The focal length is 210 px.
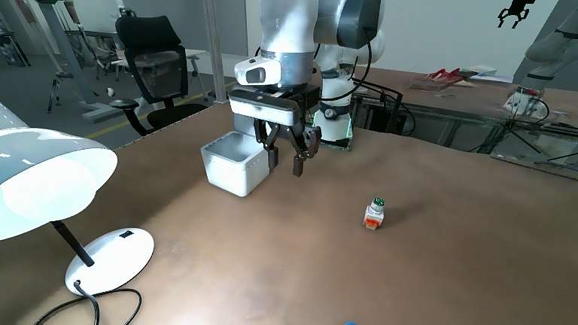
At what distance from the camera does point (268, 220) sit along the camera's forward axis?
53.8 centimetres

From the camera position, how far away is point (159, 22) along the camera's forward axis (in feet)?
5.342

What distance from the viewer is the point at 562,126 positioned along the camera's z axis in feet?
3.763

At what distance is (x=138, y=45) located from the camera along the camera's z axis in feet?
5.250

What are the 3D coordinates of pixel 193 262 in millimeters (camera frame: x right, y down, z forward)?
(-195, 204, 436)

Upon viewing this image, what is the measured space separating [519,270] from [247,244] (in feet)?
1.924

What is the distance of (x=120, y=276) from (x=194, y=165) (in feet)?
1.239

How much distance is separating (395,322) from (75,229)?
690mm

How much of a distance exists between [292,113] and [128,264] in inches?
16.40

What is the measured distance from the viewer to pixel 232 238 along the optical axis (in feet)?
1.599

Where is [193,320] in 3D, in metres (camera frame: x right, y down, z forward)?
(-0.159, 0.261, 0.355)

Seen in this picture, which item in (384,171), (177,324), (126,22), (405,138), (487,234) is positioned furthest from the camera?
(126,22)

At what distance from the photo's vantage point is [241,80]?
32.8 centimetres

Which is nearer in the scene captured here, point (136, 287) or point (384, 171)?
point (136, 287)

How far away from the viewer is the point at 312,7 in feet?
0.972

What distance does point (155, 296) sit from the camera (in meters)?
0.382

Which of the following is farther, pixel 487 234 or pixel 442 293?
pixel 487 234
